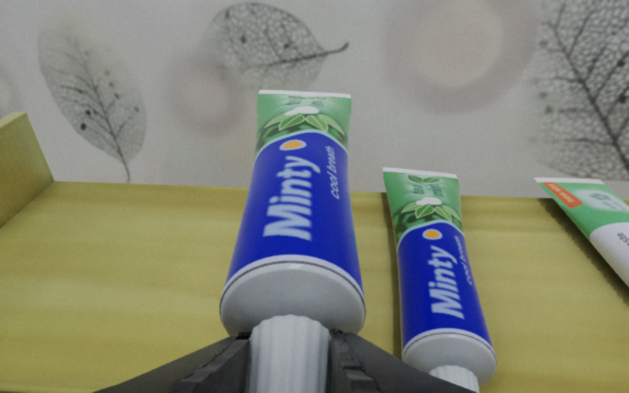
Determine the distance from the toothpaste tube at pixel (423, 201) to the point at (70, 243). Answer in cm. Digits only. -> 19.8
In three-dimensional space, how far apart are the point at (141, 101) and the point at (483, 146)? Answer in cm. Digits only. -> 30.3
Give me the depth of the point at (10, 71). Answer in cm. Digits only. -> 38.7
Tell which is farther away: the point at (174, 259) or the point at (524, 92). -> point at (524, 92)
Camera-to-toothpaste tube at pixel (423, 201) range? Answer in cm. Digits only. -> 21.8
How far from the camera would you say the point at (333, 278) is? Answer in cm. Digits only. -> 8.1
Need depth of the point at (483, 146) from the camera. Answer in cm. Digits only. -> 32.0
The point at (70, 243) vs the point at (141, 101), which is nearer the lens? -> point at (70, 243)
